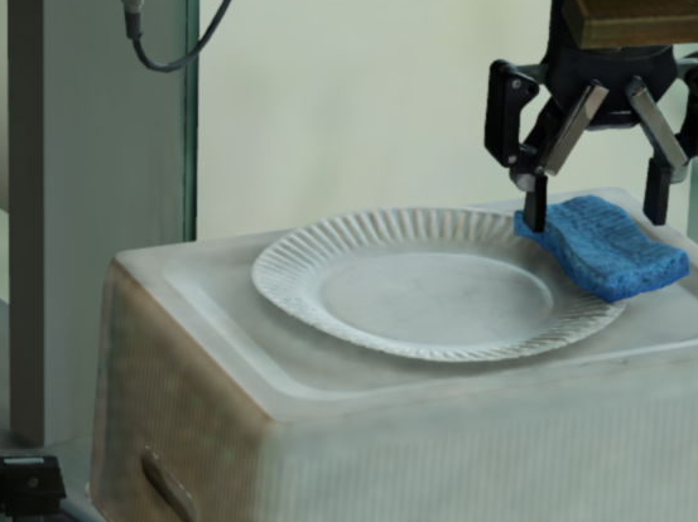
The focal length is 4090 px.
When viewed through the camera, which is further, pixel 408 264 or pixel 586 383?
pixel 408 264

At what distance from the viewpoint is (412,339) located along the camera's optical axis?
2.392 meters

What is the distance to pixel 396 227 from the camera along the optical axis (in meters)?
2.528

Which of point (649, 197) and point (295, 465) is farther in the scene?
point (649, 197)

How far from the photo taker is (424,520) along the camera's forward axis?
91.51 inches

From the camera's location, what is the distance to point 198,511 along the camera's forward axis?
2373mm

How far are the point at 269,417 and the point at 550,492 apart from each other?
0.182m

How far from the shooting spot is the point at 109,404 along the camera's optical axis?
98.24 inches

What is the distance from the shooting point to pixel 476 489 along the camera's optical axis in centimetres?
233.2

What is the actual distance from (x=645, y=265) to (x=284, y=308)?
220 mm

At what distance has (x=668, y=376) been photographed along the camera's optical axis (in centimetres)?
236.3

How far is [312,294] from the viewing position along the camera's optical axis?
2.447 metres

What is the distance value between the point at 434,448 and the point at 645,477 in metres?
0.141

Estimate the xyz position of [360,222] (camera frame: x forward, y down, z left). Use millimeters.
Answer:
(2528, -24, -7)

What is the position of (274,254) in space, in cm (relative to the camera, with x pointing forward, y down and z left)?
(247.9, -0.4, 4.5)

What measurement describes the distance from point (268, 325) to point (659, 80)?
275mm

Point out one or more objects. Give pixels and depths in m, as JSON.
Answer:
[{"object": "blue sponge", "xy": [595, 254], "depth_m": 2.440}, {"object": "white paper plate", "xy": [455, 276], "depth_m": 2.481}]
